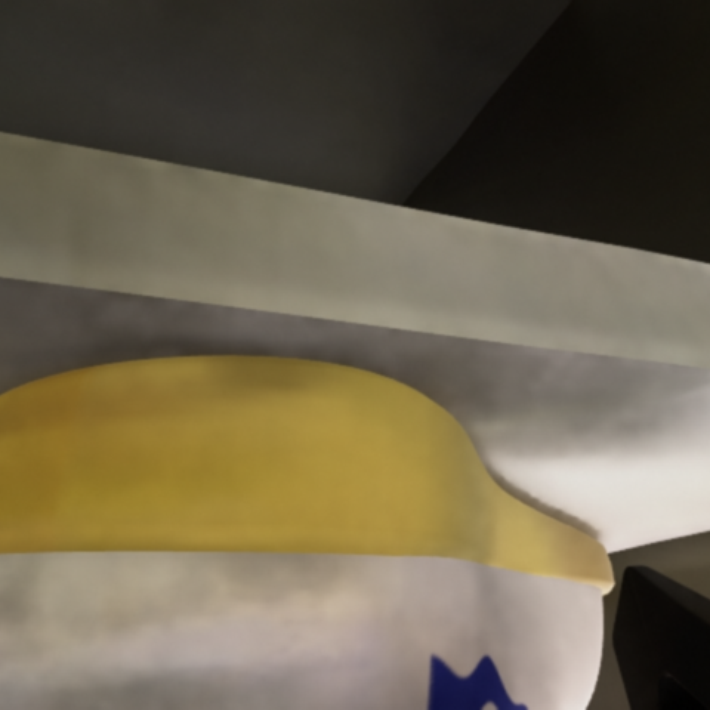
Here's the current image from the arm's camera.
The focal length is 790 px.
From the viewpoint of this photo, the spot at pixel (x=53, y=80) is thirty-three centimetres away.
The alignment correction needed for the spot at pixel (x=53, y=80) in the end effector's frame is eleven centimetres to the left and five centimetres up.
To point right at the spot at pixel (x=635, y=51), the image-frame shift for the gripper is up.
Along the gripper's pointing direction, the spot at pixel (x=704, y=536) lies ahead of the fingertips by nine centimetres.
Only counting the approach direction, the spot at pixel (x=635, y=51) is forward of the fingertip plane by nineteen centimetres.
